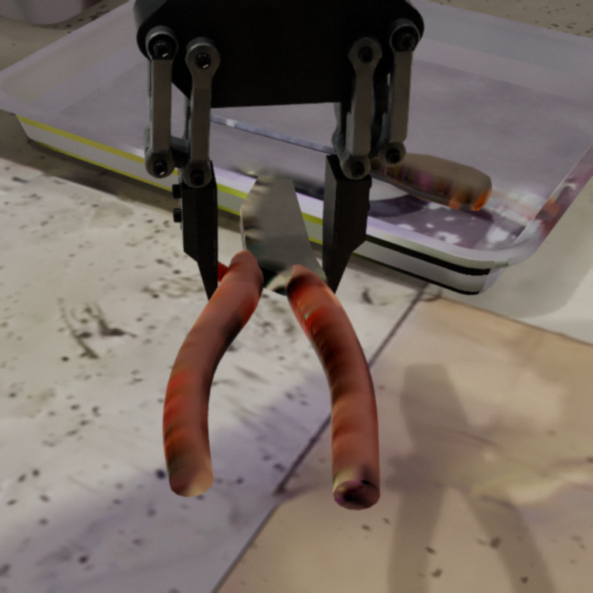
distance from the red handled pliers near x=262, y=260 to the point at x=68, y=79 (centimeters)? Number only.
43.1

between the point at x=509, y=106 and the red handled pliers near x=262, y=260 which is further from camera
point at x=509, y=106

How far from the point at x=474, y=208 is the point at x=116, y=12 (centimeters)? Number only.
34.3

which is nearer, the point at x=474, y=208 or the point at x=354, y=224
point at x=354, y=224

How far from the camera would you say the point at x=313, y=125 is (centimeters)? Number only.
76.2

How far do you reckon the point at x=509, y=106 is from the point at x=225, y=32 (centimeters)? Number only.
49.0

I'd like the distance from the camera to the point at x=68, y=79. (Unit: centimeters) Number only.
78.1

